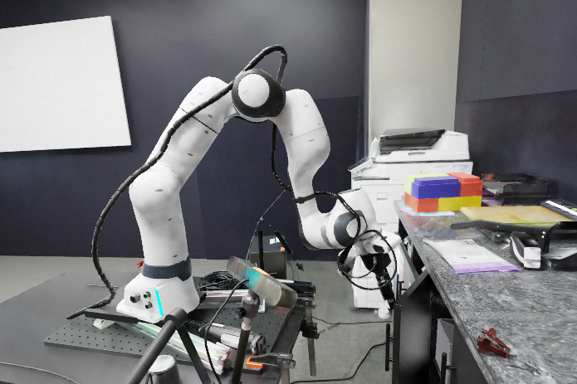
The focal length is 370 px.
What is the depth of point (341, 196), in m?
0.964
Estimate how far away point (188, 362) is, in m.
0.849
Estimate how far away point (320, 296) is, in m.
2.786
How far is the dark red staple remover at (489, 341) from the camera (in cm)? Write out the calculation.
Physical size ≈ 5.3 cm
Edge pixels: (476, 339), (504, 344)
Apparent size = √((504 − 476)² + (344 − 339)²) = 28 px
Distance = focal length × physical size / apparent size = 370 × 5.3 / 28 = 70.0 cm
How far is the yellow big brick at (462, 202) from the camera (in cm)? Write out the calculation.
Physical size ≈ 19.4 cm
Edge pixels: (438, 204), (481, 202)
Apparent size = √((481 − 438)² + (204 − 202)²) = 43 px
Distance = focal length × physical size / apparent size = 370 × 19.4 / 43 = 166.9 cm
